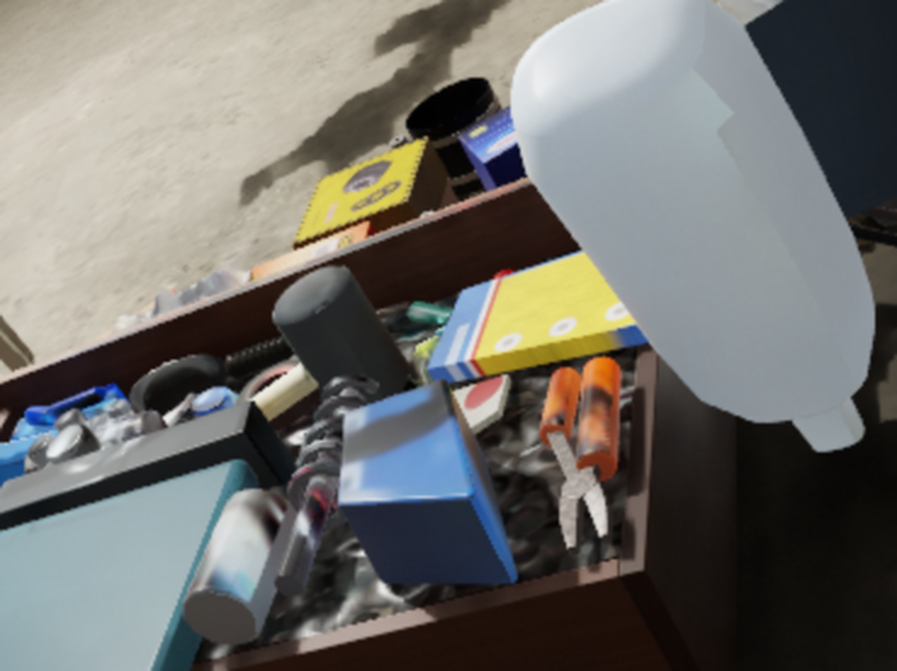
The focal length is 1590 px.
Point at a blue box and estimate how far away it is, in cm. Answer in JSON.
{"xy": [409, 526], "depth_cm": 85.1}
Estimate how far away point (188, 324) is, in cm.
129.6
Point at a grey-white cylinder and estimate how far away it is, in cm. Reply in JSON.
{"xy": [227, 601], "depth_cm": 90.3}
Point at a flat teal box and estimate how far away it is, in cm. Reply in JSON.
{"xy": [86, 582], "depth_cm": 102.2}
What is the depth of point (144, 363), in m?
1.332
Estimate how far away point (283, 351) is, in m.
1.260
